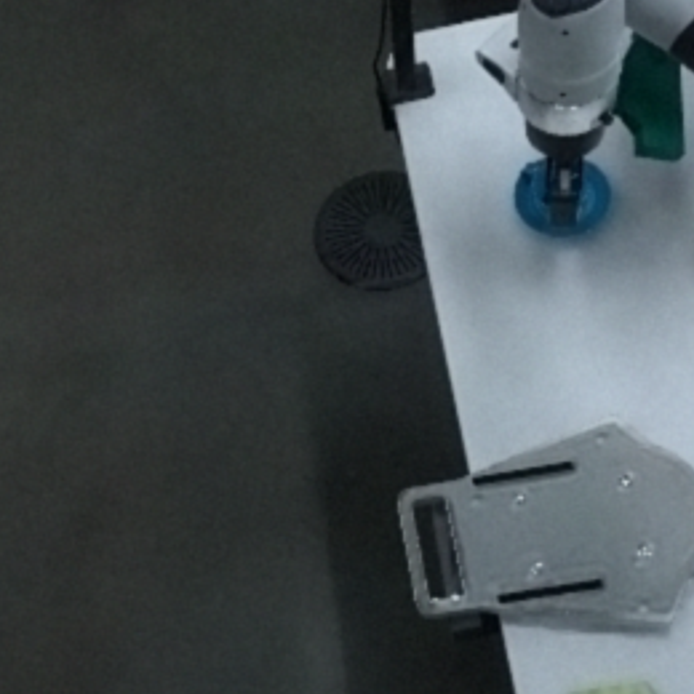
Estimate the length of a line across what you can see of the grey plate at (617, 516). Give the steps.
Actual size ≈ 16.6 cm
Edges: (545, 443), (577, 619)
Apparent size = sqrt((577 - 545)^2 + (619 - 443)^2) = 179 px
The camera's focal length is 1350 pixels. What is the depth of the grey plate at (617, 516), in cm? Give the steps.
Depth = focal length * actual size / apparent size = 1350 * 16.6 / 179 = 125.2 cm
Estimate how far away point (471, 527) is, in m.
1.268
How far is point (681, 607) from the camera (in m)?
1.216
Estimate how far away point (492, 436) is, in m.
1.324
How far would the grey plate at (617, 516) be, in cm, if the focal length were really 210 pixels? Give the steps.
Depth = focal length * actual size / apparent size = 210 * 16.6 / 179 = 19.5 cm
